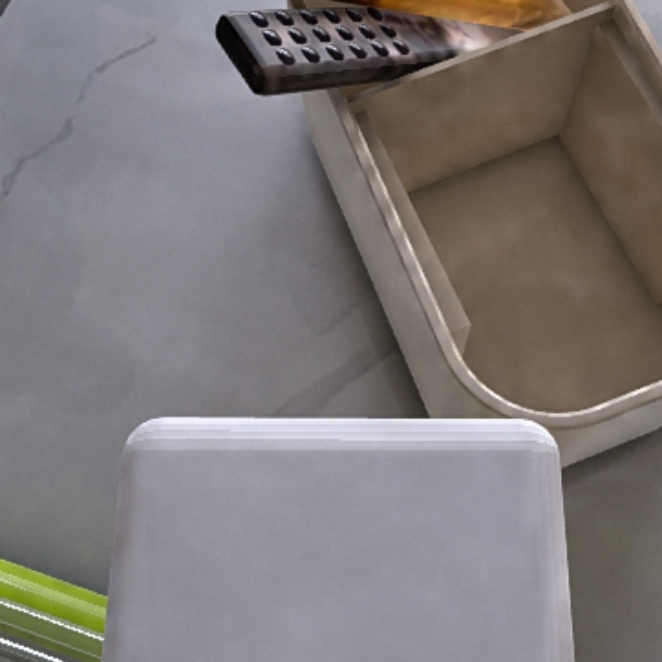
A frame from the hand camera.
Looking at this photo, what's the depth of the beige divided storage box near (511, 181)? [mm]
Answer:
~412 millimeters
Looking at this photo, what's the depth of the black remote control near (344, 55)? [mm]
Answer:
~308 millimeters
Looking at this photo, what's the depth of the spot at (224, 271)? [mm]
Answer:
~411 millimeters
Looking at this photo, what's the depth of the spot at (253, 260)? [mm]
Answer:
~412 millimeters
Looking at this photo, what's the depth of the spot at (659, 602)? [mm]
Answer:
~352 millimeters
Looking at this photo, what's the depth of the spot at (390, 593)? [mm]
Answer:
~165 millimeters
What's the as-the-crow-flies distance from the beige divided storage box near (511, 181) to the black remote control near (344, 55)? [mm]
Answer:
~134 millimeters
